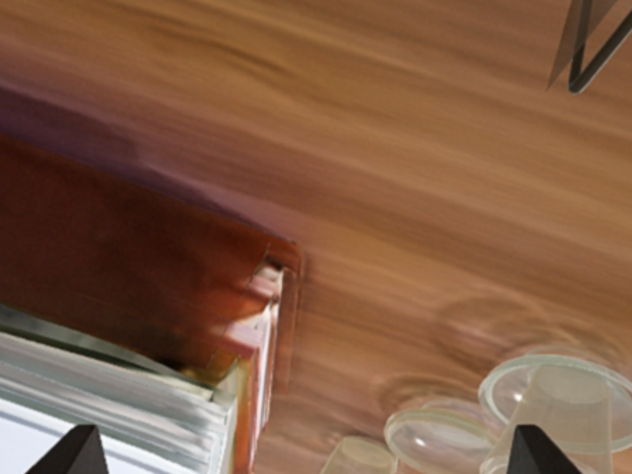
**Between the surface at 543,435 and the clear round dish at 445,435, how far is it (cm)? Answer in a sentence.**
Measured in 3D, the distance from the clear round dish at 445,435 to the surface at 543,435 is 65.3 centimetres.

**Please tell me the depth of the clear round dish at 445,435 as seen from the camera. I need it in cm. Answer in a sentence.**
The distance from the camera to the clear round dish at 445,435 is 74.8 centimetres.

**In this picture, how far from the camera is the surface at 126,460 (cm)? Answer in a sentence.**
The camera is separated from the surface at 126,460 by 53.7 centimetres.

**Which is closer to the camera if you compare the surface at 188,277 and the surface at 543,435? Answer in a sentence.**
In the depth comparison of the surface at 188,277 and the surface at 543,435, the closer one is the surface at 543,435.

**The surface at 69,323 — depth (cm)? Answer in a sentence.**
Looking through the camera, the surface at 69,323 is about 56.4 centimetres away.

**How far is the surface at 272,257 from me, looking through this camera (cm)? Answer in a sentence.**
The estimated depth of the surface at 272,257 from the camera is 63.0 centimetres.

